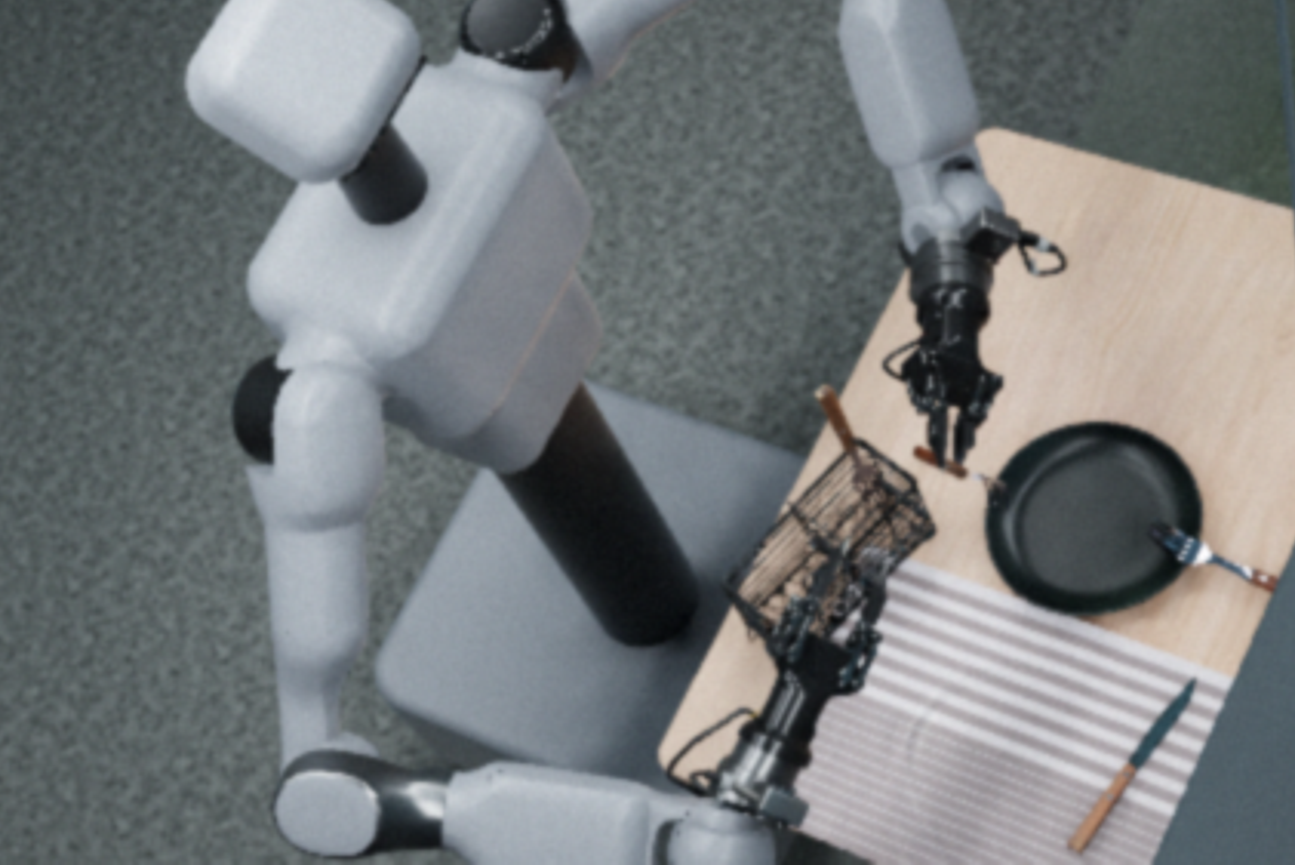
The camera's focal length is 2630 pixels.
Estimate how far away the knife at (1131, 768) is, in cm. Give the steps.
True span ≈ 20.6 cm
Endpoints: (1074, 848), (1196, 678)
Span in the image = √((1196 − 1074)² + (848 − 678)²) = 209 px
Distance from the camera = focal length × true span / span in the image = 2630 × 20.6 / 209 = 259.2 cm
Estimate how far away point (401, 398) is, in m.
2.361
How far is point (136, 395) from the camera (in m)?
3.794
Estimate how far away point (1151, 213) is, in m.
2.754
